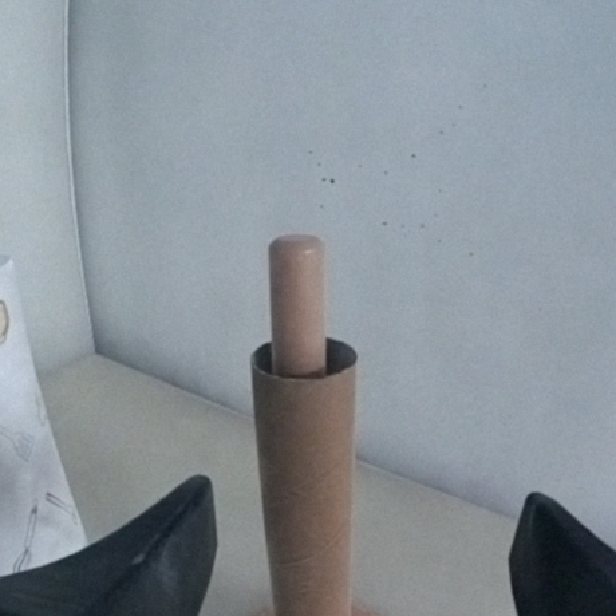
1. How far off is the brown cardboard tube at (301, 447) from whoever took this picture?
24.5 centimeters
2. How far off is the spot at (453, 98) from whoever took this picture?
44.4 centimeters
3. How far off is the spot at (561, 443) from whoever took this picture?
45.5 centimeters
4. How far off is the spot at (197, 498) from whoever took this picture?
10.7 centimeters
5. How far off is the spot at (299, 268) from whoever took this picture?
23.3 centimeters
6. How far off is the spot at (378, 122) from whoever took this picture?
49.5 centimeters
